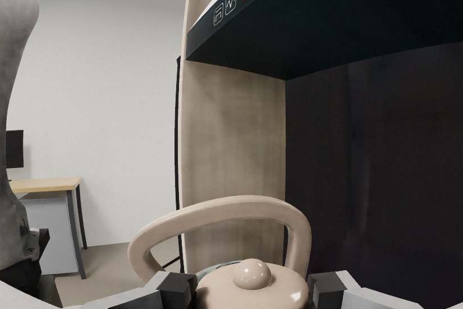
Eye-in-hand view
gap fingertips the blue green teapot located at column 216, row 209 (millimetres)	55
